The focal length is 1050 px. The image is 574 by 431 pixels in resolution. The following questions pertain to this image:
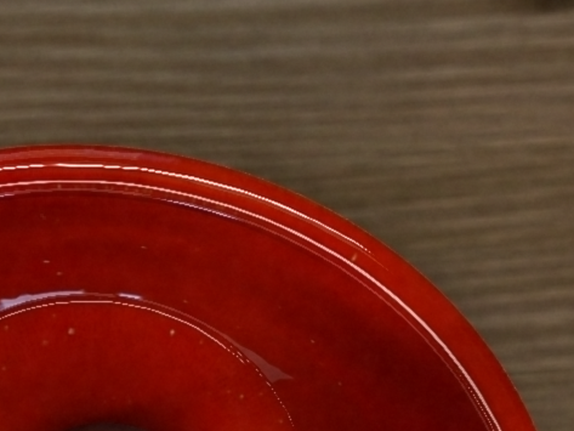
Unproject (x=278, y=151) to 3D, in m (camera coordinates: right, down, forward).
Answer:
(-0.002, -0.012, 0.206)

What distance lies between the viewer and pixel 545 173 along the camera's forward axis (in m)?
0.214

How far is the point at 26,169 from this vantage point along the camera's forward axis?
146mm

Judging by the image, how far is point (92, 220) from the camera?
173mm

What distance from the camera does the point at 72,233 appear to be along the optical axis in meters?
0.181

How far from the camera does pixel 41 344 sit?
20.3cm

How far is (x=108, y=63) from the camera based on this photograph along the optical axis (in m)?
0.198

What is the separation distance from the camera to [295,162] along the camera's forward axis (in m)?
0.207

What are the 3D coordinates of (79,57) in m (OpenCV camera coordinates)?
(-0.039, -0.030, 0.197)

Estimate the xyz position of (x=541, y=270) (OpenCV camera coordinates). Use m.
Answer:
(0.050, 0.011, 0.218)

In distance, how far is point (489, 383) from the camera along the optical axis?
0.533ft

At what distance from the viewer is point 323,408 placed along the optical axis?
20.7 cm
